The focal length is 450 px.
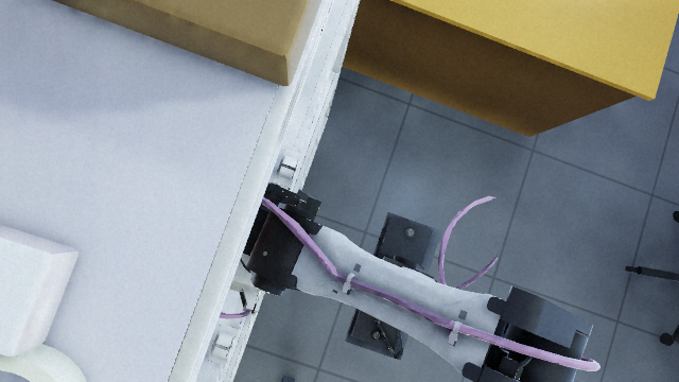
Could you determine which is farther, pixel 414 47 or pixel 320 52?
pixel 414 47

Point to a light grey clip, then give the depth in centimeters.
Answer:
[220,357], 72.2 centimeters

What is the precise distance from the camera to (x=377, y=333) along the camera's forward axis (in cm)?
72.6

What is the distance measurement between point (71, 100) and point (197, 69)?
91mm

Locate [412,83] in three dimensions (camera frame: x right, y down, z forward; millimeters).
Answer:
(326, -483, 2015)

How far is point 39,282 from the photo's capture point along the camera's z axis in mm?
278

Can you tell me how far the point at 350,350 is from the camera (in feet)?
6.600

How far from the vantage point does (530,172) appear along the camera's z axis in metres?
2.155

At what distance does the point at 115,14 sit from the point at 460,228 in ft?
6.427

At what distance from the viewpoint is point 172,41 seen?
0.320m

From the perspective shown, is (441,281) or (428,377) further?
(428,377)

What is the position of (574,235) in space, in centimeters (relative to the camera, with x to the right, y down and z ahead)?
(112.4, 21.1, 215.1)

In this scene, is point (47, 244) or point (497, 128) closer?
point (47, 244)

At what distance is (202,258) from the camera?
0.322 metres

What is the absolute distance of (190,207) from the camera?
0.324 m

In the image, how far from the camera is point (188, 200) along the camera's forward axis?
324mm

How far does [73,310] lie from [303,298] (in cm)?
174.6

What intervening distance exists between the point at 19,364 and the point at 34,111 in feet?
0.556
